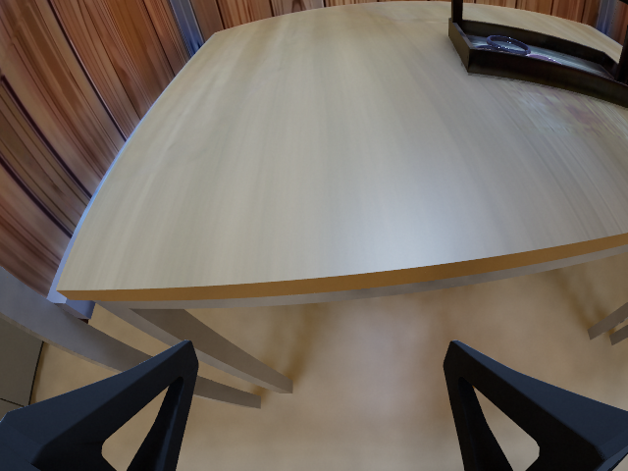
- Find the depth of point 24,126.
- Approximately 216 mm.
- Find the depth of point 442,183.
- Approximately 190 mm.
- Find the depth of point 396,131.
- Approximately 230 mm.
